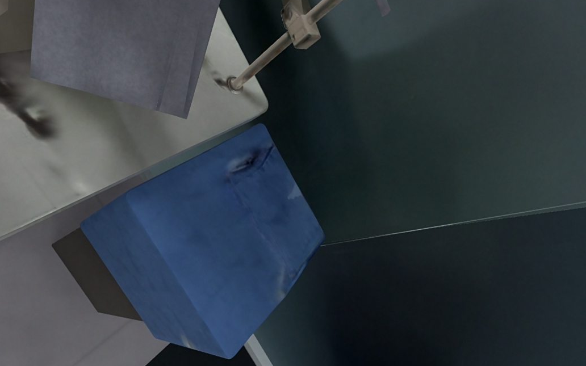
How far does the camera sit from the blue block @ 167,253 (centimeters)? Roughly is fine. Answer in JSON.
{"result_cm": 47}
How far does the camera sit from point 256,284 (centimeters)? Roughly is fine. Answer in JSON.
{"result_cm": 55}
How far does the camera sit from point 180,343 (centimeters)? Roughly is fine. Answer in JSON.
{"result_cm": 59}
How far does the camera sit from point 210,186 (centimeters)? Roughly is fine. Answer in JSON.
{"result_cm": 54}
How far does the camera sit from point 210,236 (centimeters)? Roughly is fine. Answer in JSON.
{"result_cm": 52}
How far does the camera sit from point 167,76 (centimeters)? Roughly is fine. Answer in JSON.
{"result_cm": 20}
Point 68,80 and point 246,269: which of them is farther from the lens? Answer in JSON.
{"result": "point 246,269"}
